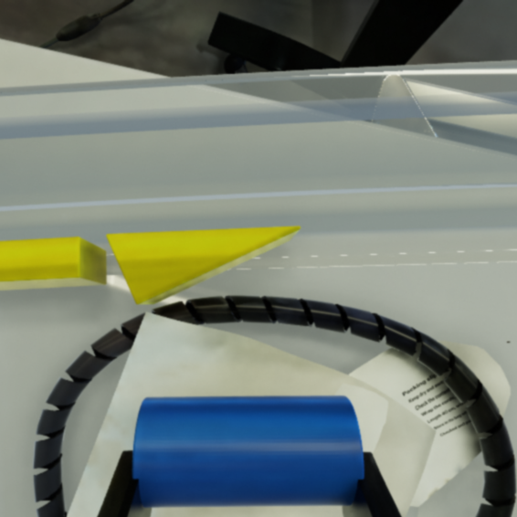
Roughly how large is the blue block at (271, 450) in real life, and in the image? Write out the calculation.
True size ~ 5.9 cm
Edge pixels: (132, 452), (362, 450)
Apparent size = sqrt((362 - 132)**2 + (452 - 450)**2) = 230 px
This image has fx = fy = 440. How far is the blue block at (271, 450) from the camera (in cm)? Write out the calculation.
Distance from the camera = focal length * true size / apparent size = 440 * 5.9 / 230 = 11.3 cm
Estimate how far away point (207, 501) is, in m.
0.116
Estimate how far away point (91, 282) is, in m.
0.163
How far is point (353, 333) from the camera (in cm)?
16.7
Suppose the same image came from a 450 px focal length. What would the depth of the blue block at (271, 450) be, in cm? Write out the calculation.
Distance from the camera = focal length * true size / apparent size = 450 * 5.9 / 230 = 11.5 cm
